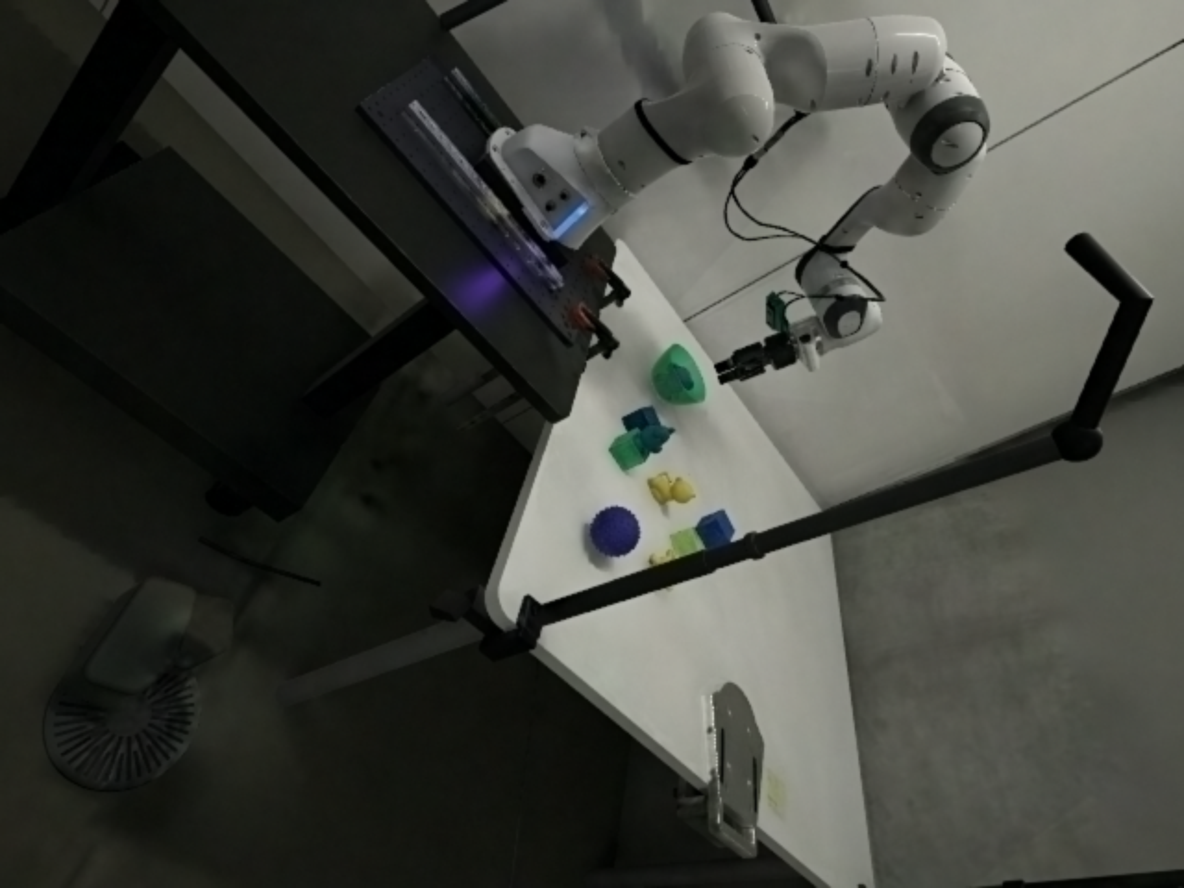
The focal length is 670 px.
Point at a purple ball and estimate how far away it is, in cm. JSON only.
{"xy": [609, 524], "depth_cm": 109.0}
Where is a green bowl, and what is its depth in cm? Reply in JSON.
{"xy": [659, 372], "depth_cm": 154.3}
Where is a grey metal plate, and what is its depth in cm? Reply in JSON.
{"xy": [737, 809], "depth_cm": 112.8}
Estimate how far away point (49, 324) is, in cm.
111.9
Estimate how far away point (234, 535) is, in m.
1.422
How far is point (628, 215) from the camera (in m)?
1.768
